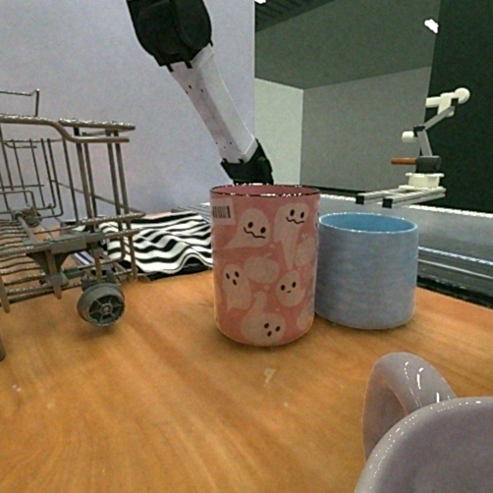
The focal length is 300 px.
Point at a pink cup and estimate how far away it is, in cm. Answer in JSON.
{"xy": [247, 294], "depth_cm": 21.8}
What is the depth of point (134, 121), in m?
0.752
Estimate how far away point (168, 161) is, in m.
0.833
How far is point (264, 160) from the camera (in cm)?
59.3
